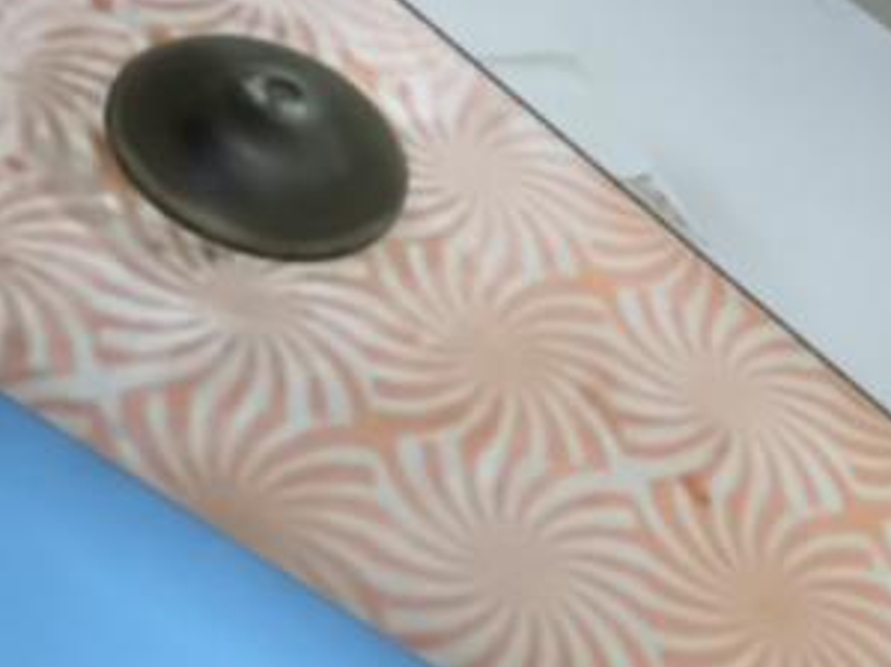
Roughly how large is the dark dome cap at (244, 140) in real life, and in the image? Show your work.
Real size: about 3.0 cm
Edges: (116, 76), (397, 217)
Apparent size = sqrt((397 - 116)^2 + (217 - 76)^2) = 314 px
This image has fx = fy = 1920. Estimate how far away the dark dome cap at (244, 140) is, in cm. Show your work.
Distance from the camera = focal length * real size / apparent size = 1920 * 3.0 / 314 = 18.3 cm
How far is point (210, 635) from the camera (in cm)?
13.2
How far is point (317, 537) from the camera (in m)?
0.15
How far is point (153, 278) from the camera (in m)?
0.17
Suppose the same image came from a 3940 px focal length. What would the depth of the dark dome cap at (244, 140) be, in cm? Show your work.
Distance from the camera = focal length * real size / apparent size = 3940 * 3.0 / 314 = 37.6 cm
